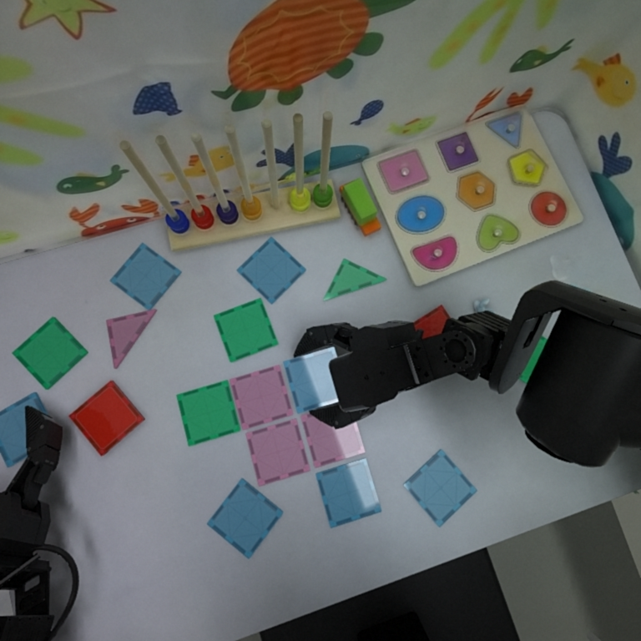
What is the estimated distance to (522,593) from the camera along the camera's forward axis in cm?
126.1

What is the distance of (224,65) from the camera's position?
375mm

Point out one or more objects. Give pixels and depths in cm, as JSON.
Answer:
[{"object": "blue square tile", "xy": [344, 485], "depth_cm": 57.1}, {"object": "shape peg puzzle board", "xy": [458, 224], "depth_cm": 63.7}, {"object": "wooden bead rack", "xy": [287, 216], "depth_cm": 62.5}, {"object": "green square tile", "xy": [206, 402], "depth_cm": 58.2}, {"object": "pink square tile", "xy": [254, 400], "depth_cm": 58.5}]

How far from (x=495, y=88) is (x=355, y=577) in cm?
72.3

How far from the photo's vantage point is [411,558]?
564 mm

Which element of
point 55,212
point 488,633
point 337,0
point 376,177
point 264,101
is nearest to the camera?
point 337,0

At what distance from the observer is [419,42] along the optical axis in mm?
438

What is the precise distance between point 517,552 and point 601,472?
2.882 ft

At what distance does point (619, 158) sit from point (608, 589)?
1348 mm

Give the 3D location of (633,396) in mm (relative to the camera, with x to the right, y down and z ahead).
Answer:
(221, 54, 289)

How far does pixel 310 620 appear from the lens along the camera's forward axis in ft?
3.100

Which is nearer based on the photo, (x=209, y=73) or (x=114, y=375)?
(x=209, y=73)

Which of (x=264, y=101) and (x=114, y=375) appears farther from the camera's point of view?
(x=114, y=375)

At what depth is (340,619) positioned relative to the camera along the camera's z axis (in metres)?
0.947

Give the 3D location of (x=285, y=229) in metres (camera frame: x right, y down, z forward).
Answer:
(-0.055, -0.141, 0.632)

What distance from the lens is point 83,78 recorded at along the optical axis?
1.134 ft

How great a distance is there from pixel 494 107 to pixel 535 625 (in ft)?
4.783

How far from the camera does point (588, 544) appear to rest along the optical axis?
1290 millimetres
